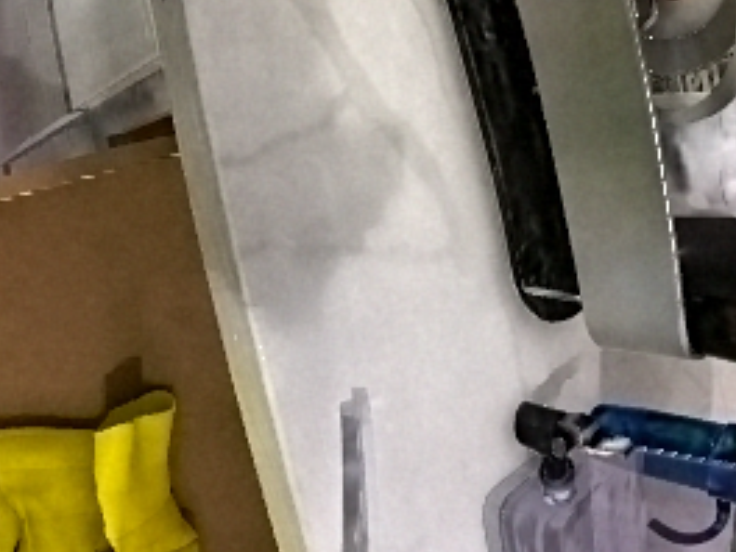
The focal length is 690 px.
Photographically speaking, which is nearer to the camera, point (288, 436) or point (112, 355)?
point (288, 436)

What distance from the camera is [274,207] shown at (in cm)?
32.7

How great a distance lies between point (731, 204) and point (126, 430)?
0.399 meters

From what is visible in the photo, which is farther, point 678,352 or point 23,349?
point 23,349

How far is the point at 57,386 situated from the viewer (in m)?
0.457

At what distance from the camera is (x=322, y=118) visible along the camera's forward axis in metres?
0.342

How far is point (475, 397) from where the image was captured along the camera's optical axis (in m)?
0.429

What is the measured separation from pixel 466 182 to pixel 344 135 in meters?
0.096

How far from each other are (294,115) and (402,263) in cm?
10.4

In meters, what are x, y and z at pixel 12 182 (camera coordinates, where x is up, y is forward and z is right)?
(0.052, 0.330, -0.188)

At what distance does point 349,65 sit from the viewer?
13.84 inches

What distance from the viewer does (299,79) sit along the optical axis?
1.089 ft

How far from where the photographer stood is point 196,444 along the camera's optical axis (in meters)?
0.532

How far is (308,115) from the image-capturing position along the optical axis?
0.336m

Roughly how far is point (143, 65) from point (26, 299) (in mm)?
190

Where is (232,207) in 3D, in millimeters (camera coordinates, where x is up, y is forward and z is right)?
(32, 312, -62)

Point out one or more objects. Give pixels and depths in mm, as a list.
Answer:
- yellow glove (37, 531): 392 mm

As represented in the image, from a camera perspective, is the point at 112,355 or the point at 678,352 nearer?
the point at 678,352
